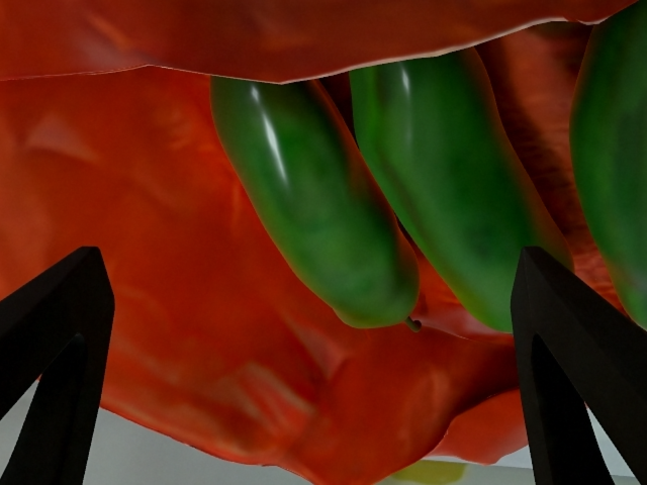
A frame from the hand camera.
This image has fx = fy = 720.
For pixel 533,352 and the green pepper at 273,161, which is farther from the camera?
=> The green pepper at 273,161
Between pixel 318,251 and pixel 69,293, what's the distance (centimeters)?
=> 10.2 cm
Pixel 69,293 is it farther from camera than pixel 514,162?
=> No
